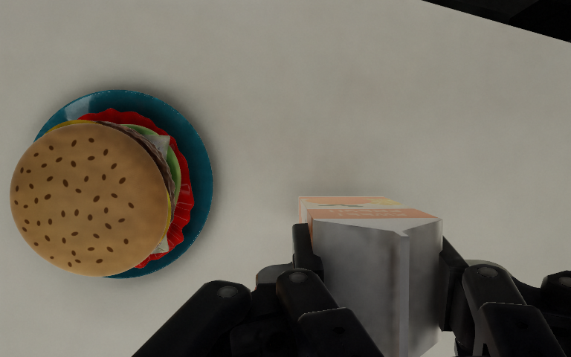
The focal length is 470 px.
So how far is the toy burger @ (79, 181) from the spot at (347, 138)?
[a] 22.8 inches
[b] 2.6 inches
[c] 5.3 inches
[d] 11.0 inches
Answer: [c]
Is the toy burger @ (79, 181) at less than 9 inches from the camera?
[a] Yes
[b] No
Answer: [a]
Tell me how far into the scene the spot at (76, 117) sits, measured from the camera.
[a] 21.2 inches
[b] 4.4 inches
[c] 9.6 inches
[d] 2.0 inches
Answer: [c]
